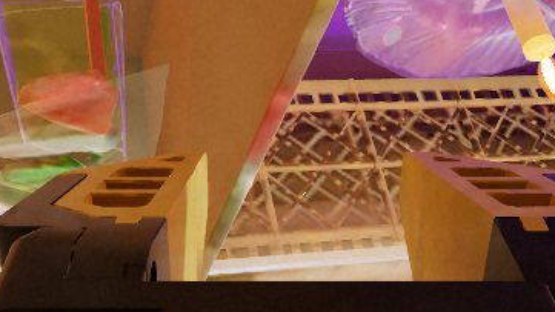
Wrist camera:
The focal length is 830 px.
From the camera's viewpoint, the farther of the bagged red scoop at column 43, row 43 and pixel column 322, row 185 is pixel column 322, row 185.
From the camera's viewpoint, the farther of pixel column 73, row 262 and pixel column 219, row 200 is pixel column 219, row 200.
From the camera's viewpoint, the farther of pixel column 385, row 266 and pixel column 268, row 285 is pixel column 385, row 266.
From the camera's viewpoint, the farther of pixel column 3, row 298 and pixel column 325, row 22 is pixel column 325, row 22.
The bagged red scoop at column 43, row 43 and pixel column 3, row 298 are 26.1 centimetres apart.
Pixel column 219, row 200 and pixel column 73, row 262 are 22.0 centimetres apart.
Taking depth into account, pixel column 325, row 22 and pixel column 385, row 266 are 27.0 centimetres apart.
